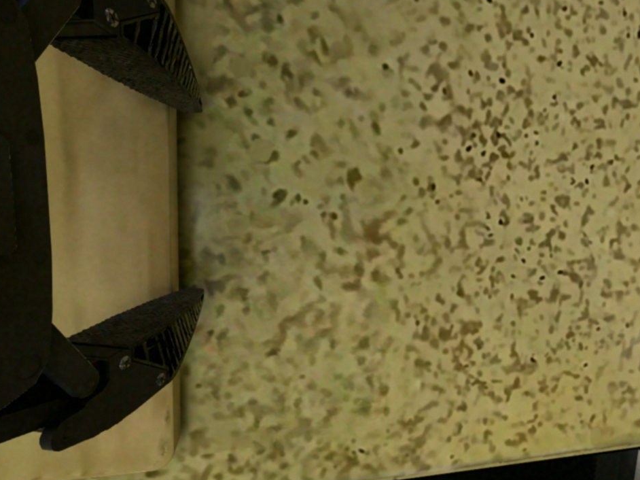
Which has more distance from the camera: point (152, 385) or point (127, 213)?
Point (127, 213), it's more distant.
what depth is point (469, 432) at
Approximately 235 mm.
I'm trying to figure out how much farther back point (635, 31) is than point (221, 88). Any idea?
41 mm.
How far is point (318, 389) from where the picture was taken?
Somewhere near 212 mm.
